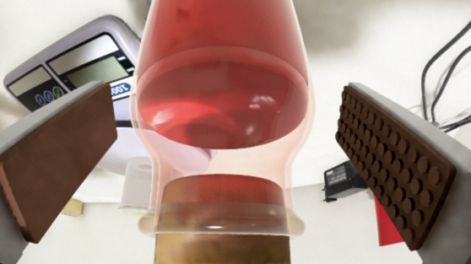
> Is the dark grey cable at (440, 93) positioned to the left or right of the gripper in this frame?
right
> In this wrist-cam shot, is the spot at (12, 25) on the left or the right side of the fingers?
left
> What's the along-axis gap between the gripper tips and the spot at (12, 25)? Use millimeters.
74 mm
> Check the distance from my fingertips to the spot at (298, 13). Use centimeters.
9.7 cm
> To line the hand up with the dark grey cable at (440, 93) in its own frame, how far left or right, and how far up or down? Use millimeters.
right 207 mm and down 22 mm
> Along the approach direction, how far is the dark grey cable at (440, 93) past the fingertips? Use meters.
0.112 m
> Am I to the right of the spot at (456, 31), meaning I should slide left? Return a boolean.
false
